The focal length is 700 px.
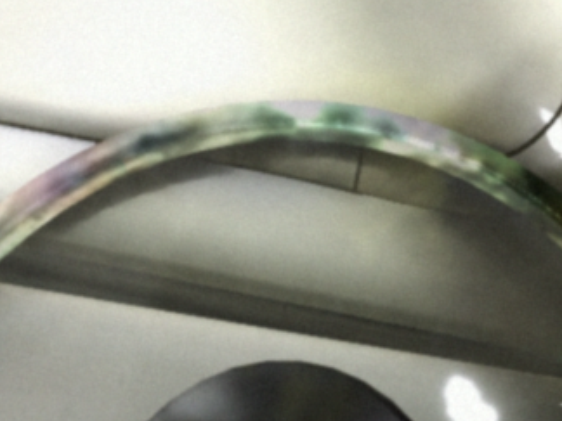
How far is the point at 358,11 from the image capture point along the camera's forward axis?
18.7cm

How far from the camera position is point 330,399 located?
10.5 centimetres

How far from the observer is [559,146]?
0.580 ft

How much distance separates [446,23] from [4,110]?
11.9 centimetres

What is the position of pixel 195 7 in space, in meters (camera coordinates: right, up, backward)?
(-0.023, 0.055, -0.194)

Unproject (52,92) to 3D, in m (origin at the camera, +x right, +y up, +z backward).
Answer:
(-0.059, 0.031, -0.190)

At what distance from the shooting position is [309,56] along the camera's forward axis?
18.5 centimetres

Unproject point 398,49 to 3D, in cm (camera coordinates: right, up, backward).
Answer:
(3.1, 4.3, -18.4)

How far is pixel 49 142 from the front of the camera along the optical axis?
0.19m

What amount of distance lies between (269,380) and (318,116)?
8.2 centimetres

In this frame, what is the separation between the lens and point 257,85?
18.5cm

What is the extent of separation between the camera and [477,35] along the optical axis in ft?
0.61

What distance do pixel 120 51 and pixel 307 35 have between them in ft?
0.17

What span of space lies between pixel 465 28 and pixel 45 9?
11.5cm

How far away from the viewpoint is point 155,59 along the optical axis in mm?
190

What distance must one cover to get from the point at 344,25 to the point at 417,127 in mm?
37

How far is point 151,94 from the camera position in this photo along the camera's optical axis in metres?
0.19
